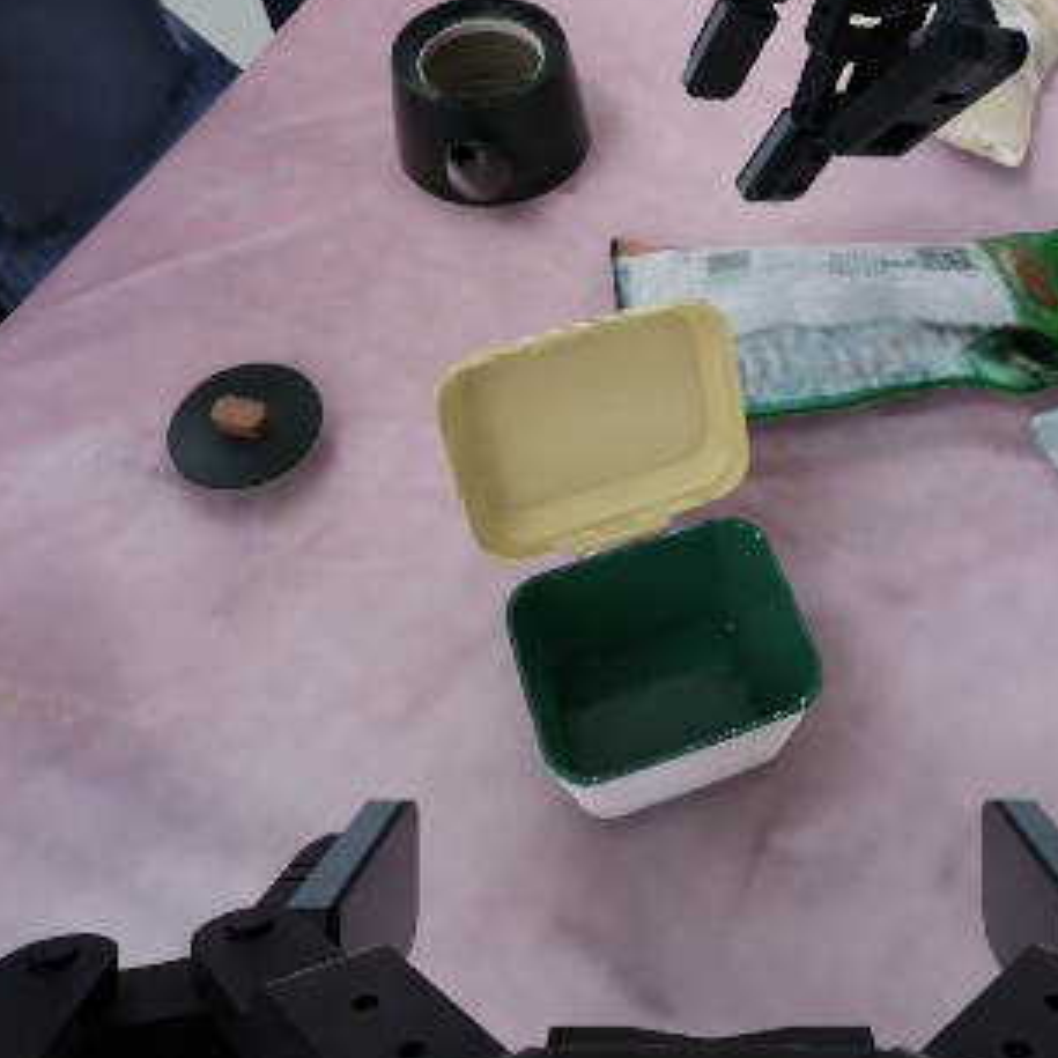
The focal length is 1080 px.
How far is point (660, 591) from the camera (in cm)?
36.8
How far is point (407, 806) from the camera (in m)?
0.158
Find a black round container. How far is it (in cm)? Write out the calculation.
Location: (504, 143)
Opposite edges: (392, 122), (578, 76)
Span in the image = sqrt((578 - 392)**2 + (122 - 76)**2) = 192 px
Physical span ~ 8.9 cm
Distance from the camera = focal length * physical span / span in the image = 1080 * 8.9 / 192 = 50.1 cm
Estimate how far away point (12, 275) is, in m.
0.687
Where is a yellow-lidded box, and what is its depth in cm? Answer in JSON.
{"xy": [653, 643], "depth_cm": 38.9}
